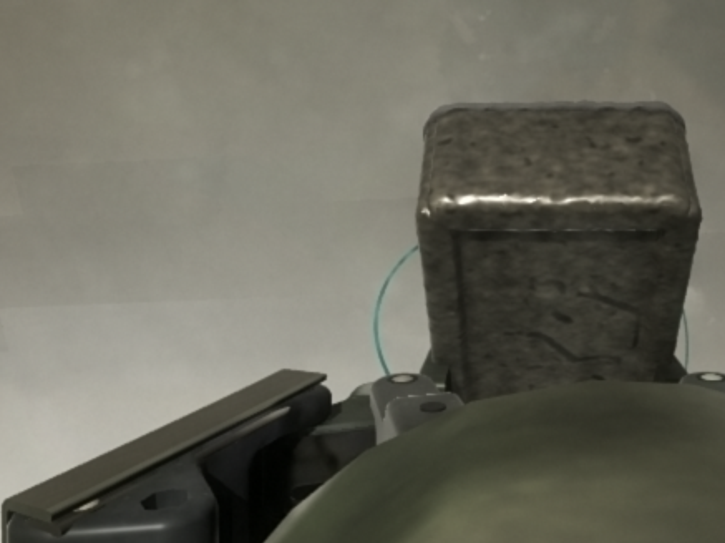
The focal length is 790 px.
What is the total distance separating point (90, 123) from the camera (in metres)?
0.395

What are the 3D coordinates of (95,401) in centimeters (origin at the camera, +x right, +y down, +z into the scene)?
(-13.2, 6.3, 46.2)

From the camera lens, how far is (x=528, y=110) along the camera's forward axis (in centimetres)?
14.6

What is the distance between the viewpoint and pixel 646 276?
0.466 feet

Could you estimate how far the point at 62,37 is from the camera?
1.246 ft

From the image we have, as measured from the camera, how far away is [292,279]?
0.411 metres

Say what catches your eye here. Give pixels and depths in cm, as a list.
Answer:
- grey rectangular block (530,266): 14.5 cm

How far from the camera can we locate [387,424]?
0.129 m

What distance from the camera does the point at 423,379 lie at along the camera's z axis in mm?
152

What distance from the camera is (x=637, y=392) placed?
59mm

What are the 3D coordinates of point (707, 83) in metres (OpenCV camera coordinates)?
(0.157, -0.085, 0.330)
